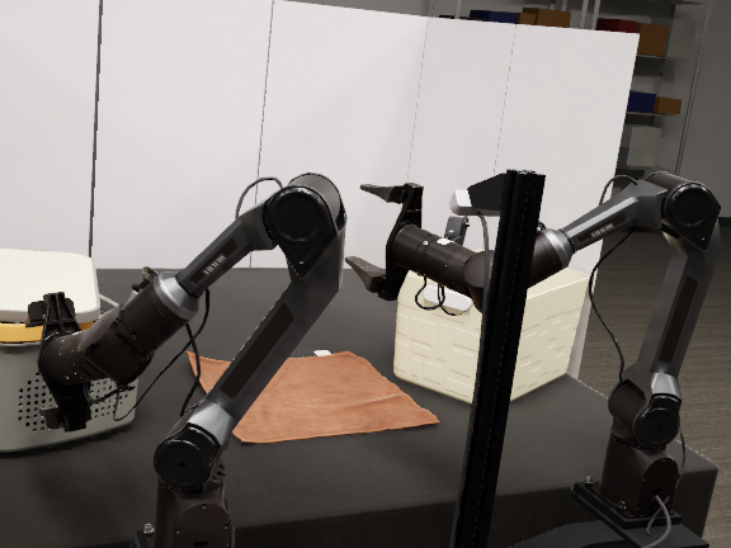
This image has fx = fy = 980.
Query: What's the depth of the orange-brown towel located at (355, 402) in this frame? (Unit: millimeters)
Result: 1640 millimeters
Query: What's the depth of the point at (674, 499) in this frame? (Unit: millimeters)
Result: 1530 millimeters
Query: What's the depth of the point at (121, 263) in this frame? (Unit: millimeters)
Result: 2310 millimeters
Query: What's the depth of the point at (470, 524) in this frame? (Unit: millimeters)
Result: 1084 millimeters
